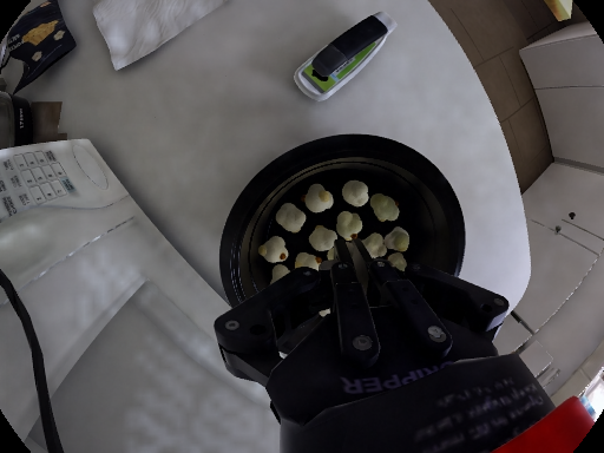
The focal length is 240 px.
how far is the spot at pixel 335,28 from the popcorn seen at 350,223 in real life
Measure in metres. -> 0.194
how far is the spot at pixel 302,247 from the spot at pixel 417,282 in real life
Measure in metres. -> 0.107
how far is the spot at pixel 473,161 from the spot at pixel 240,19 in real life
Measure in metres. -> 0.301
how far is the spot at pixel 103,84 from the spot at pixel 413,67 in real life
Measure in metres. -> 0.354
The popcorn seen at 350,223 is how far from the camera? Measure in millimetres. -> 178
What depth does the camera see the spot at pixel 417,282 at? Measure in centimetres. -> 11.3
